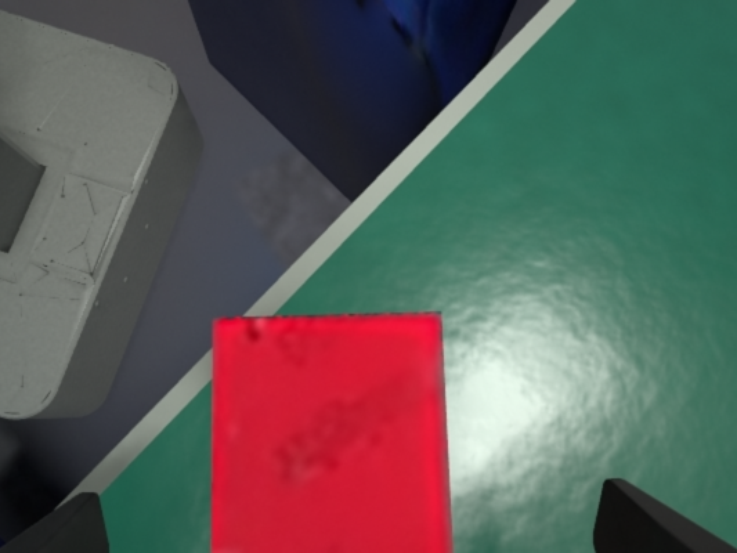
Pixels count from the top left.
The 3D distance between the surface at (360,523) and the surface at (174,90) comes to 83 cm.
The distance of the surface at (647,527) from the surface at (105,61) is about 93 cm.
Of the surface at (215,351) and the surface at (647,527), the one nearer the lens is the surface at (647,527).
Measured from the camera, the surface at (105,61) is 87 cm away.
